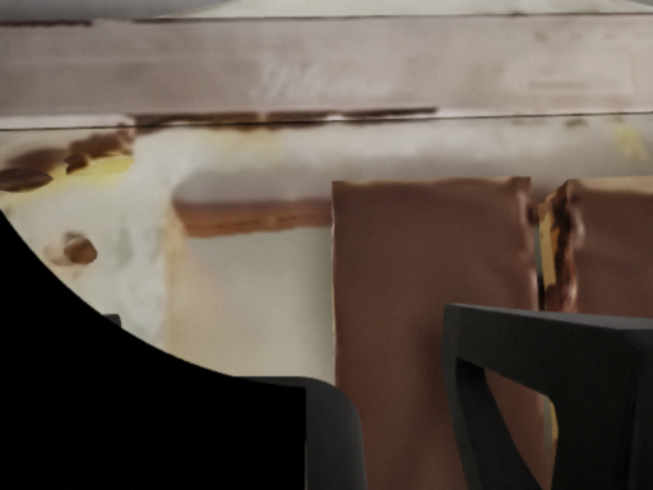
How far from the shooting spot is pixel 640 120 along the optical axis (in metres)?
0.194

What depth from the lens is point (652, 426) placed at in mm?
61

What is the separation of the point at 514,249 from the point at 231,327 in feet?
0.266

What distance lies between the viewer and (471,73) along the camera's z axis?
0.196 meters

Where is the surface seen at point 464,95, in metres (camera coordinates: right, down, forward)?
(0.043, -0.046, 0.194)

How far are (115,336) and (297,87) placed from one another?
18.5 cm

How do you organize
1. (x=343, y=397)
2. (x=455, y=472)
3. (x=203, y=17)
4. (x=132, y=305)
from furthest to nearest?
(x=203, y=17) → (x=132, y=305) → (x=455, y=472) → (x=343, y=397)

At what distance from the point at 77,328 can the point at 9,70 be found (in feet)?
0.687

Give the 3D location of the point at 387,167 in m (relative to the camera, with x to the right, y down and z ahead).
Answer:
(0.018, -0.023, 0.191)

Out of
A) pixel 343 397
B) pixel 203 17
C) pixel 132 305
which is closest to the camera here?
pixel 343 397

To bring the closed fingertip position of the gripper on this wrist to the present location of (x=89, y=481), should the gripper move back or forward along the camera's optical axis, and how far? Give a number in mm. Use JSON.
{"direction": "back", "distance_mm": 120}

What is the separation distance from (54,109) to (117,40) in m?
0.029

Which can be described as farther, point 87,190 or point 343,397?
point 87,190

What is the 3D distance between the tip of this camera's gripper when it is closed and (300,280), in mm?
46

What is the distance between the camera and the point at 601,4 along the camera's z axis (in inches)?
8.00

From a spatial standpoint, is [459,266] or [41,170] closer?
[459,266]

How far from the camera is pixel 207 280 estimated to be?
18.3cm

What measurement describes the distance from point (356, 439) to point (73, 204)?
0.158 metres

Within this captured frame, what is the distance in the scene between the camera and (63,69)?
196 mm

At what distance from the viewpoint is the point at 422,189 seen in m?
0.163

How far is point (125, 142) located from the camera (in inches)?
7.60

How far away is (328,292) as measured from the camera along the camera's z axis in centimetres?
18.2

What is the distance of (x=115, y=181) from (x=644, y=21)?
17.3 centimetres

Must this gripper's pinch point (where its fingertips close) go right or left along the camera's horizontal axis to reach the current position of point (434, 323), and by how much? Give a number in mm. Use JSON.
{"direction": "right", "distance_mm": 37}

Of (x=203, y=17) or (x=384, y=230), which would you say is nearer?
(x=384, y=230)

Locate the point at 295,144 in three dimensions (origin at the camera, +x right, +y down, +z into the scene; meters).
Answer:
(-0.010, -0.031, 0.193)

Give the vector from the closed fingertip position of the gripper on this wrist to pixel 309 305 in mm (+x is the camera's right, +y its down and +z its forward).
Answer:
(5, -3, 43)
